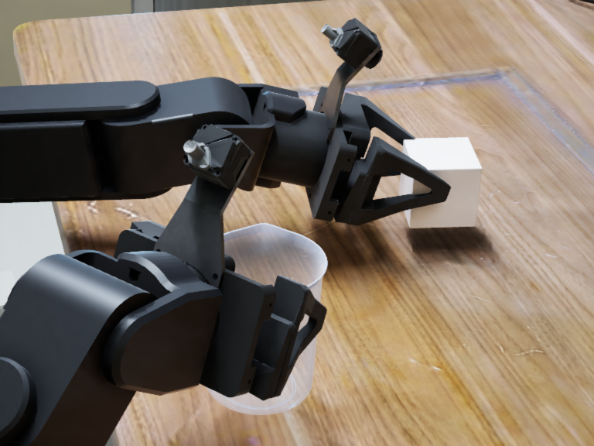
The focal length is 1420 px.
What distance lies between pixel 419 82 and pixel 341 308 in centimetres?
40.2

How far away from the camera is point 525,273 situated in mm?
1084

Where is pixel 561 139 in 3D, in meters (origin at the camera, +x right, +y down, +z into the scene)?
(0.239, -0.075, 1.280)

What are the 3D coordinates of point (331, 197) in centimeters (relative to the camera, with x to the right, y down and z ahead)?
(2.6, -1.9, 106.7)

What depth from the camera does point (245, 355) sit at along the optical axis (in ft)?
2.52

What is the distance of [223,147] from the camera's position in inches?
29.95

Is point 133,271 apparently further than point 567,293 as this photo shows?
No

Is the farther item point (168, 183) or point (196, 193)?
point (168, 183)

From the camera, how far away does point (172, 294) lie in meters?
0.72

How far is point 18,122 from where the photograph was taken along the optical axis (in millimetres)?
1030

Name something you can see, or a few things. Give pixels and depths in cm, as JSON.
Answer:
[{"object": "small white box", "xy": [449, 162], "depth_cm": 107.3}]

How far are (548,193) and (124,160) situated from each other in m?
0.38

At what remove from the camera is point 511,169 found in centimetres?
122.8

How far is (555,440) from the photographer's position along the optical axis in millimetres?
914

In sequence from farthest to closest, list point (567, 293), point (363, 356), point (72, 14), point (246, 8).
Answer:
1. point (72, 14)
2. point (246, 8)
3. point (567, 293)
4. point (363, 356)

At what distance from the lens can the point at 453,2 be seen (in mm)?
1555

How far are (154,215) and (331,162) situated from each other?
18.2cm

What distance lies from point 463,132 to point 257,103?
0.28m
